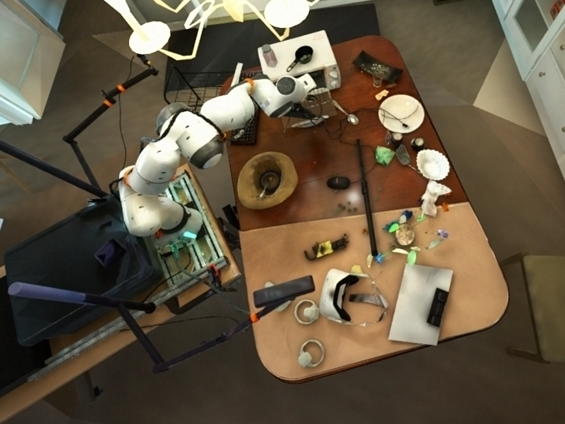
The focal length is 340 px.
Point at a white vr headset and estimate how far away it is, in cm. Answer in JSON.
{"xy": [332, 291], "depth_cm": 130.3}
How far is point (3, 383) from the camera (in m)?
1.222
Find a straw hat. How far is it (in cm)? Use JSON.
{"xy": [288, 171], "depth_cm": 150.5}
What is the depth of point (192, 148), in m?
0.964
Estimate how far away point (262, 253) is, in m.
1.478
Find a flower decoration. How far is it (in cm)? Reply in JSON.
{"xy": [406, 239], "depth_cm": 138.8}
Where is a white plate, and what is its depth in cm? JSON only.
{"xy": [396, 106], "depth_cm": 170.0}
